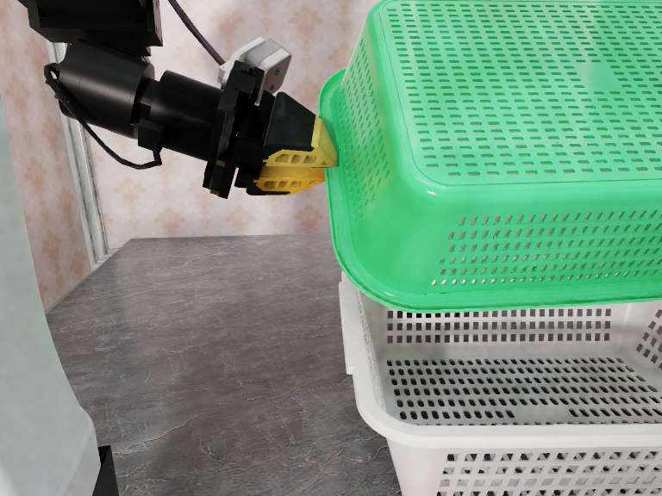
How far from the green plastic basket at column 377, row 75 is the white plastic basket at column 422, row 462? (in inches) 9.9
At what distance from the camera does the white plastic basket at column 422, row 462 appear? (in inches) 9.6
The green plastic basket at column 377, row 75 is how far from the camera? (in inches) 11.5
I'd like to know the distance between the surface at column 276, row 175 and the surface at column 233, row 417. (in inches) 8.6
